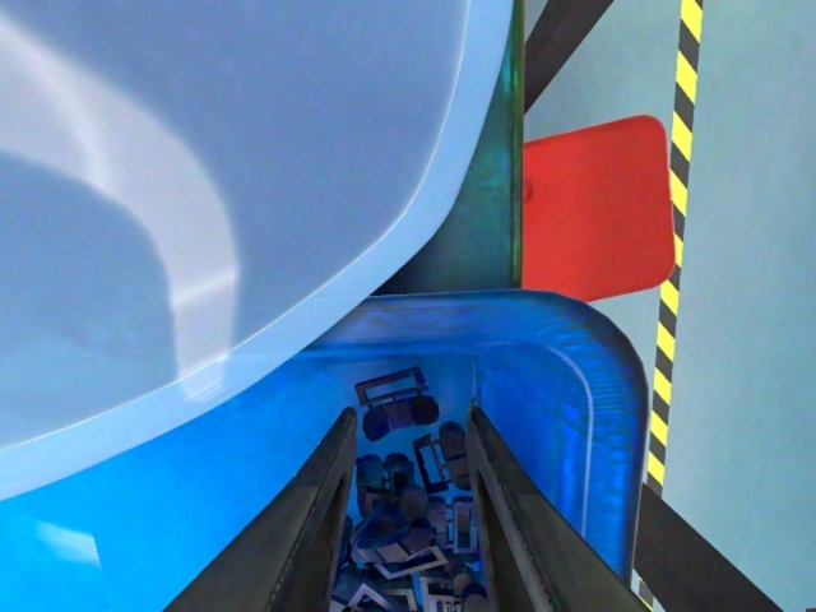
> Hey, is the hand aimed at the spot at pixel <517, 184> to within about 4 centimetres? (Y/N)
N.
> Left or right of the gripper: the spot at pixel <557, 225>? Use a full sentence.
Horizontally, the spot at pixel <557, 225> is offset from the gripper to the right.
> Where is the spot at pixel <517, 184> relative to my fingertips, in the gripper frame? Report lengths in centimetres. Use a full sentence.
In gripper coordinates, the offset from the fingertips to the spot at pixel <517, 184> is 3.8 centimetres right, 7.5 centimetres up and 4.6 centimetres forward.
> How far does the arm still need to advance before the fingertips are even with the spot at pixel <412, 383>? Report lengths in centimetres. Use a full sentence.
Measured along the approach axis, the fingertips are short of the spot at pixel <412, 383> by 1.1 centimetres.
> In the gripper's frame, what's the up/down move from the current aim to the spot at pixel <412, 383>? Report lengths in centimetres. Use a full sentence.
The up/down offset of the spot at pixel <412, 383> from the tool axis, in the tool frame, is 0.6 centimetres up.
